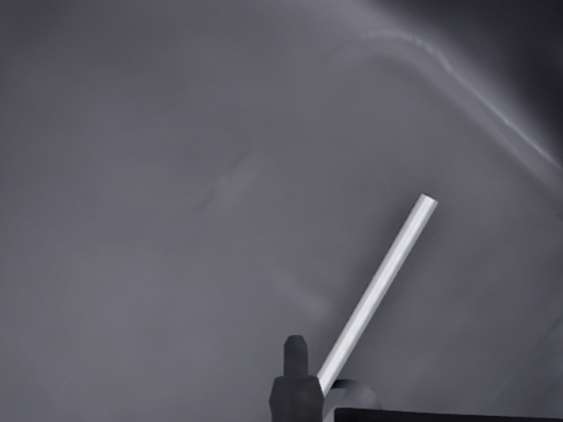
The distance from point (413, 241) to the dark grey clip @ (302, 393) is 2.7 inches.
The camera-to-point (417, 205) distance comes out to 5.6 inches.
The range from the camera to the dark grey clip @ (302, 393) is 3.2 inches.
